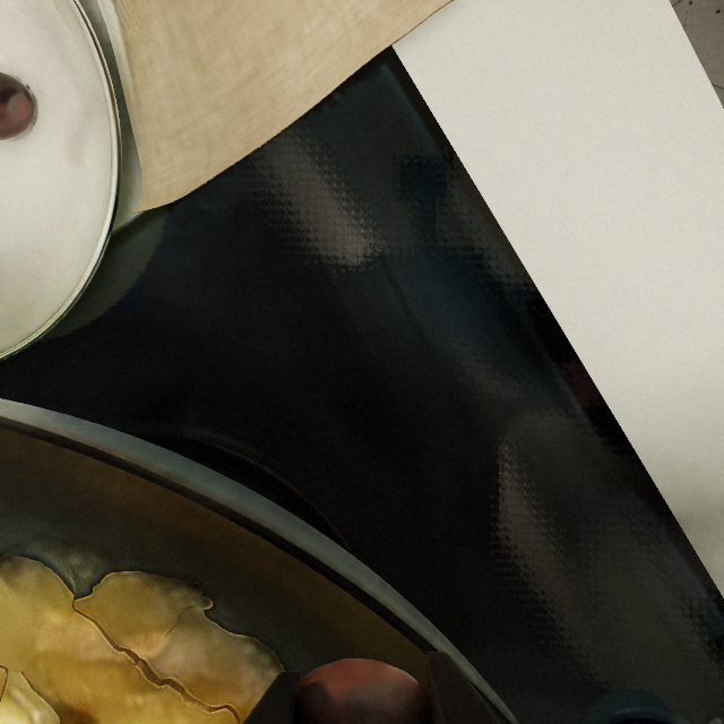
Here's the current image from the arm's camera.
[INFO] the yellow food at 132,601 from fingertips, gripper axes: left by 3.2 inches, down by 2.9 inches, forward by 4.7 inches
